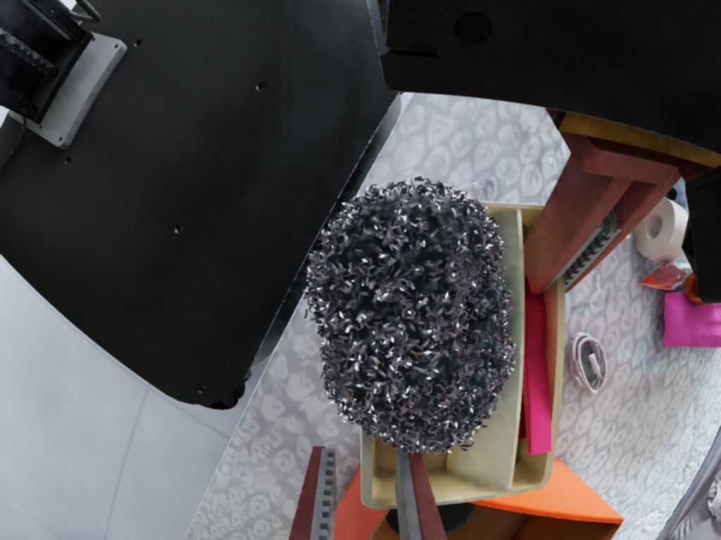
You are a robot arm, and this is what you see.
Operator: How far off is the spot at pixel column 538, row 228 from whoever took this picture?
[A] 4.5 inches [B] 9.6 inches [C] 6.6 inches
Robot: A
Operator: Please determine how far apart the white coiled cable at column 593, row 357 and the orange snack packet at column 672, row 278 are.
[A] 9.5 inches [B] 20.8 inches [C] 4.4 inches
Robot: C
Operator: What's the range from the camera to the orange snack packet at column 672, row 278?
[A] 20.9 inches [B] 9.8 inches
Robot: B
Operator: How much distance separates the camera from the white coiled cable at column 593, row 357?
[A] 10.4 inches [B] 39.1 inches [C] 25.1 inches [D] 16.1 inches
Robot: A
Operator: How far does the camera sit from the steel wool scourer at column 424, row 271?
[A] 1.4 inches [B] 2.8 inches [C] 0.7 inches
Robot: B
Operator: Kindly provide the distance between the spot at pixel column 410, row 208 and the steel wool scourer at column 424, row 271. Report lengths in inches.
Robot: 0.6 inches
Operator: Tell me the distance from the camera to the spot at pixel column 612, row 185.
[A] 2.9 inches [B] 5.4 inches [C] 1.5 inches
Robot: A
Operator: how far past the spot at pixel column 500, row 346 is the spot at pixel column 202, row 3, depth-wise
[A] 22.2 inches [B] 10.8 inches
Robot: B
